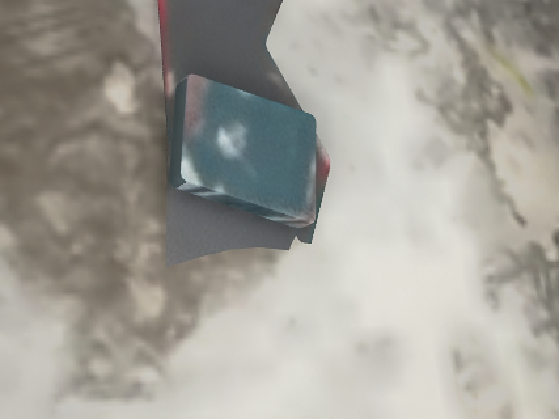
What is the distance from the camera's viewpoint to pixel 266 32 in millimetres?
367

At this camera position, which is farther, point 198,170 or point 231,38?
point 231,38

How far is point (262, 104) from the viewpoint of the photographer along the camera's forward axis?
1.151 ft

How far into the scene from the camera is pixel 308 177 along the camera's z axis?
0.352m

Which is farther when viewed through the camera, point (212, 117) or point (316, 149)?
point (316, 149)

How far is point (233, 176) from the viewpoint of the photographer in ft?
1.119

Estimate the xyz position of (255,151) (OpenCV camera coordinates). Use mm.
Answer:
(-6, -15, 346)

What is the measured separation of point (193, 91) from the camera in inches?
13.43

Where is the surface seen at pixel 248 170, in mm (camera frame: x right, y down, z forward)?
(-8, -10, 343)

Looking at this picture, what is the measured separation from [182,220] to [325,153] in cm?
5.0

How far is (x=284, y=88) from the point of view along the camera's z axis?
1.197ft

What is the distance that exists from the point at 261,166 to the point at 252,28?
44mm

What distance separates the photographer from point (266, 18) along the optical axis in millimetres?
368

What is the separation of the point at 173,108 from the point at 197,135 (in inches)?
0.49

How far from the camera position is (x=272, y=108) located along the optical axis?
1.155 ft

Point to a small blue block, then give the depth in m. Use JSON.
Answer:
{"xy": [272, 152], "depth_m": 0.349}
